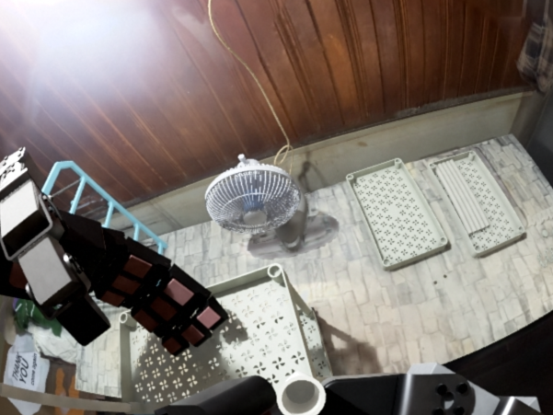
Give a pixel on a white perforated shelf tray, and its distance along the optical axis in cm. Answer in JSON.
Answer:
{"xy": [426, 213], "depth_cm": 58.7}

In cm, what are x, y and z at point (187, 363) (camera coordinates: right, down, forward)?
(-11.3, 20.4, 30.7)

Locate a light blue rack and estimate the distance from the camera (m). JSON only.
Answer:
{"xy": [138, 224], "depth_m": 0.656}

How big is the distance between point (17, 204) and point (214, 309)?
22.7 cm

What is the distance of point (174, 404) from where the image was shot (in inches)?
2.91

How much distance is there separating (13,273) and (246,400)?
0.25 m

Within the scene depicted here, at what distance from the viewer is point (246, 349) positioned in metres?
0.30

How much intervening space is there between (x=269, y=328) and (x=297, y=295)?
0.10 metres

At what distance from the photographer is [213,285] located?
0.34 meters

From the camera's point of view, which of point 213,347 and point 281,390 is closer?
point 281,390

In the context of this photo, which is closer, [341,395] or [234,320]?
[341,395]

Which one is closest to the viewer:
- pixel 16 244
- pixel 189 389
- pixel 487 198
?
pixel 16 244

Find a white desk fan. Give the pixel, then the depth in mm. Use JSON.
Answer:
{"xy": [249, 212], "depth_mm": 516}

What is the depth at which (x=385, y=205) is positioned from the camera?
0.63 metres

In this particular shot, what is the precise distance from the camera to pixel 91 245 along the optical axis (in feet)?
0.69

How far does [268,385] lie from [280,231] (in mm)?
570

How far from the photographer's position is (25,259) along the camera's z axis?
0.12m

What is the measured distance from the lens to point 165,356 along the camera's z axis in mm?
320

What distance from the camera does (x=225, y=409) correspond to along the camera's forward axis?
0.212 ft

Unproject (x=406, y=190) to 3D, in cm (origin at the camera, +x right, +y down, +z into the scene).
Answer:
(32.2, -4.4, 63.8)
